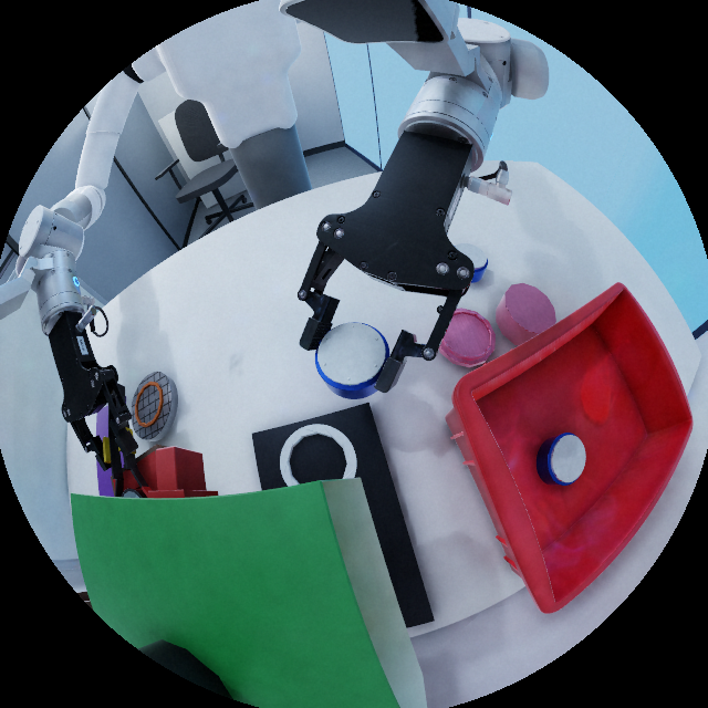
[request] how far apart the short blue cylinder at <336, 355> and the red plastic bin at <571, 375>
I need it in cm.
[reply] Around 22.9 centimeters, point to point.
[request] Depth of the short blue cylinder at <336, 355> from the viewer (cm)?
[reply] Approximately 14.3 centimeters.
[request] Answer this for the image: the round grey disc at <163, 409> closer to the camera than the surface at <407, 450>? Write 1 for yes and 0 for no.
[reply] 0
